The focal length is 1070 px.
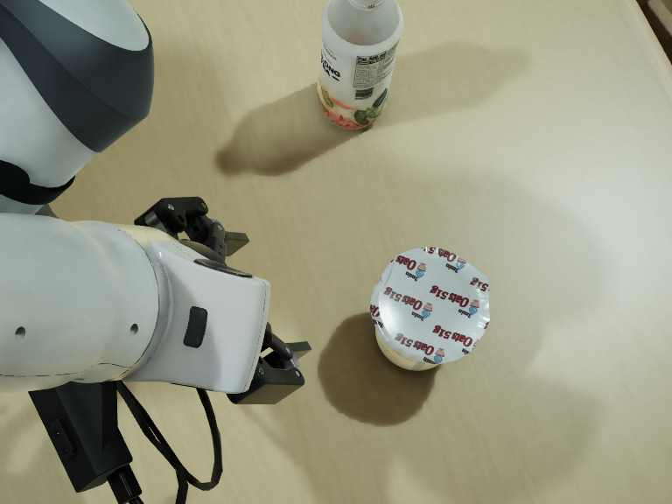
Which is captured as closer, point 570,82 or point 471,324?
point 471,324

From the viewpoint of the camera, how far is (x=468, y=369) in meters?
0.944

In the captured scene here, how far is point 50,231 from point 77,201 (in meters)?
0.477

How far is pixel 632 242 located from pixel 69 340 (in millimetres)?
632

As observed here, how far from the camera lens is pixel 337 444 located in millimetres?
916

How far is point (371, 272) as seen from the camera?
0.969 m

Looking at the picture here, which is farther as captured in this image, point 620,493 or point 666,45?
point 666,45

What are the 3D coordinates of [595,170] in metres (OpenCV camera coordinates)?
(0.245, -0.077, 1.013)

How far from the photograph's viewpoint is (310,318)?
0.952 metres

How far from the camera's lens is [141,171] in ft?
3.246

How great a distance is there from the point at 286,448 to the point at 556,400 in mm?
239

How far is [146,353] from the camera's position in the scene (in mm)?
571

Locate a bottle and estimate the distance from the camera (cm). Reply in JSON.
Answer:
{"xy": [364, 99], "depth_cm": 95.0}

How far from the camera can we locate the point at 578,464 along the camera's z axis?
36.29 inches

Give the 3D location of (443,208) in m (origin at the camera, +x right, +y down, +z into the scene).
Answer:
(0.099, -0.040, 0.993)

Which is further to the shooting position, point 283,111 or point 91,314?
point 283,111

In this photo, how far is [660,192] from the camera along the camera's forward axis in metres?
1.010

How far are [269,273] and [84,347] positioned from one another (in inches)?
17.81
